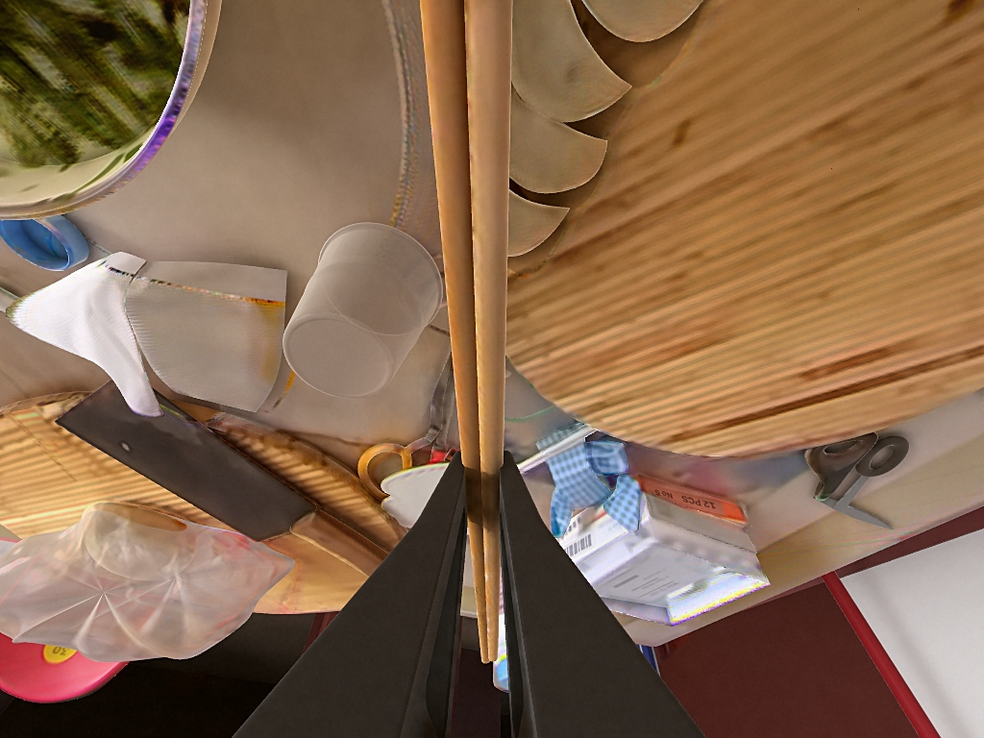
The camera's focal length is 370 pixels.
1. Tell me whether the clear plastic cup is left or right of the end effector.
Left
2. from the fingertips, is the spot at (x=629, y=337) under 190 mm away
Yes
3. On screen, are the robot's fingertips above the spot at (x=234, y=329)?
No
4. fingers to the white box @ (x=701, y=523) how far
Approximately 297 mm
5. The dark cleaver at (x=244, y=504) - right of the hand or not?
No
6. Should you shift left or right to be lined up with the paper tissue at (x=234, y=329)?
Left
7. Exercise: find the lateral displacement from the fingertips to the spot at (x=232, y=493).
Left: 229 mm
